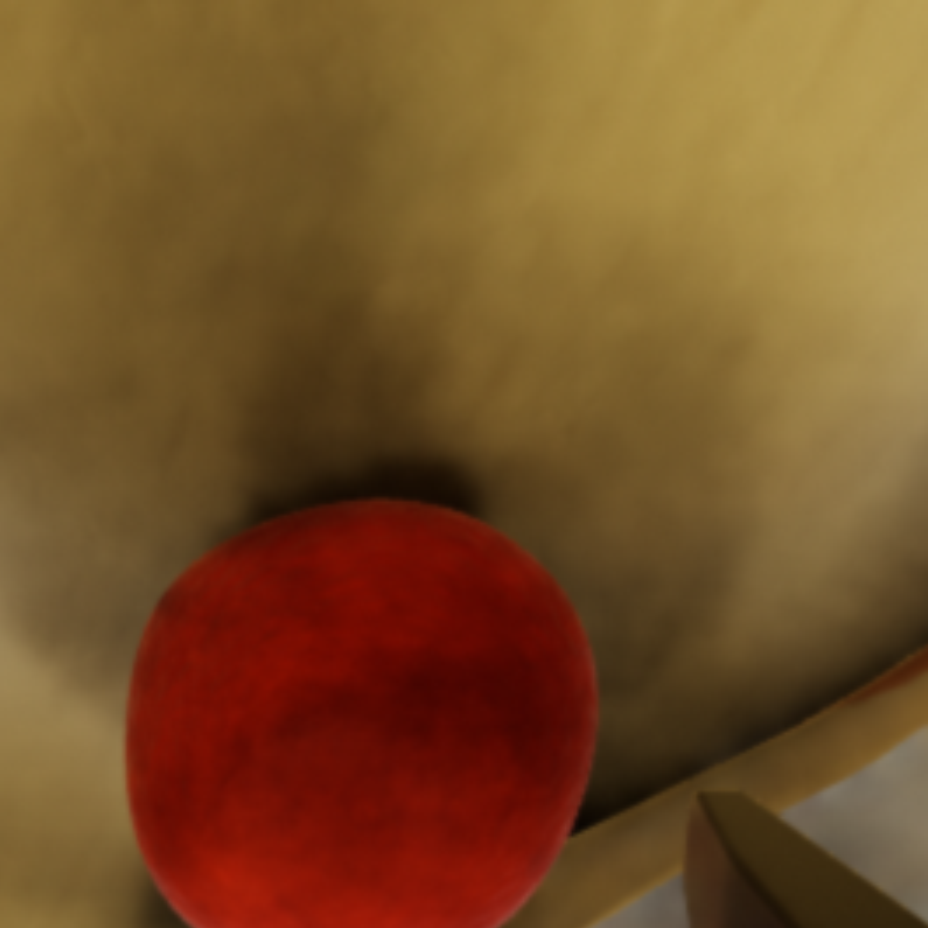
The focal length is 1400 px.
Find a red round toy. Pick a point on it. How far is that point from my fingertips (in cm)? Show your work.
Where the fingertips would meet: pixel (338, 842), depth ≈ 12.2 cm
Red round toy: pixel (435, 660), depth ≈ 11.2 cm
Ahead = object depth - fingertip depth = 11.2 - 12.2 = -1.0 cm
Right of the fingertips ≈ 0.8 cm
Down from the fingertips ≈ -1.6 cm
Straight-line distance = sqrt(ahead^2 + right^2 + down^2) = sqrt((-1.0)^2 + 0.8^2 + (-1.6)^2) = 2.0 cm
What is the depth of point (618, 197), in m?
0.12
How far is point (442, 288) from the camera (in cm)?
12.5
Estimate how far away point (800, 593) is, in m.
0.15
